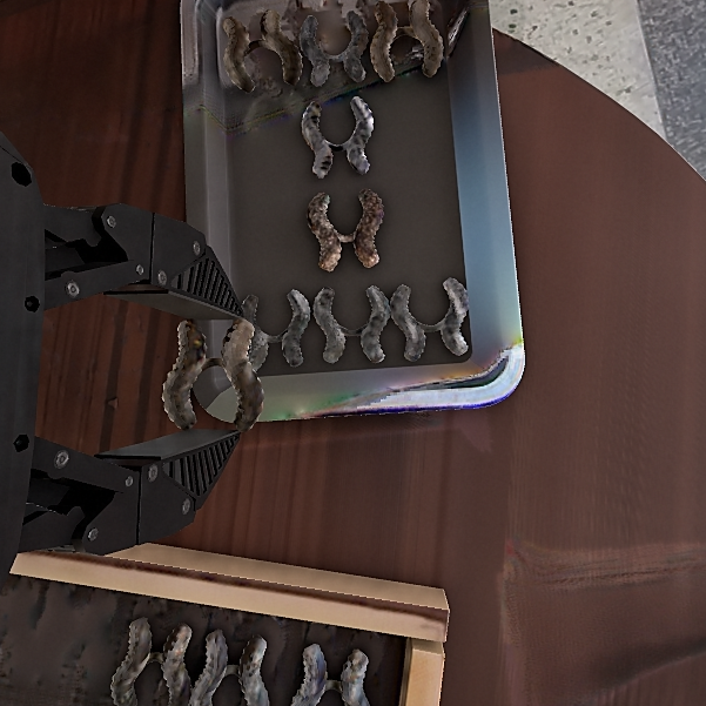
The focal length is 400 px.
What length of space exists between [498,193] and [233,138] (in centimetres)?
18.2

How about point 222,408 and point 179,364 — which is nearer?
point 179,364

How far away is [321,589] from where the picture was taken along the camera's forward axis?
0.232 m

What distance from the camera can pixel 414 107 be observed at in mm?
263

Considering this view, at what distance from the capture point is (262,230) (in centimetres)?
26.6

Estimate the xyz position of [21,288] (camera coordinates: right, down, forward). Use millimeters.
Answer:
(-57, -11, 70)

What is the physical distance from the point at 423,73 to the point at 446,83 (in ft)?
0.058

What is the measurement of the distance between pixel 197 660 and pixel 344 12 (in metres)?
0.438

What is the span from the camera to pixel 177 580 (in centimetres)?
23.8

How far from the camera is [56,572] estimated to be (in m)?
0.243

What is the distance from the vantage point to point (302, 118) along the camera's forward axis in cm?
26.9

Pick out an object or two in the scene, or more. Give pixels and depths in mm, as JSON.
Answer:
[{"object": "grey h-shaped ornament", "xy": [380, 303], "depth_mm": 251}, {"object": "bumpy h-shaped ornament", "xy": [179, 395], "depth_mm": 194}]

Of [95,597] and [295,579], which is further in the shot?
[95,597]

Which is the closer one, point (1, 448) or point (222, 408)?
point (1, 448)

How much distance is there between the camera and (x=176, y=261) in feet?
0.473

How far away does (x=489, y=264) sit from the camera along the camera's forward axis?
0.791 ft

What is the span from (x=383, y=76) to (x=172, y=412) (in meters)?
0.245

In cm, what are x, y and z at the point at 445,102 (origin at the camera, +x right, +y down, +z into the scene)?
(6.3, -16.8, 26.2)
